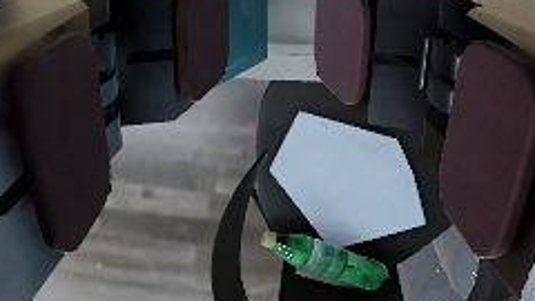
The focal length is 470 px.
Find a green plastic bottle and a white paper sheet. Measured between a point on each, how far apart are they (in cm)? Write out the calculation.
Green plastic bottle: at (360, 268), depth ≈ 90.3 cm
White paper sheet: at (351, 166), depth ≈ 86.3 cm
Difference in the image plane ≈ 21.4 cm
Depth difference = 90.3 − 86.3 = 4.0 cm
Total distance = √(difference in the image plane² + depth difference²) = √(21.4² + 4.0²) = 21.8 cm
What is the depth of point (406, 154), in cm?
86.2
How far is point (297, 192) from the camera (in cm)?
88.6
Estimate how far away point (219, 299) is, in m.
0.73
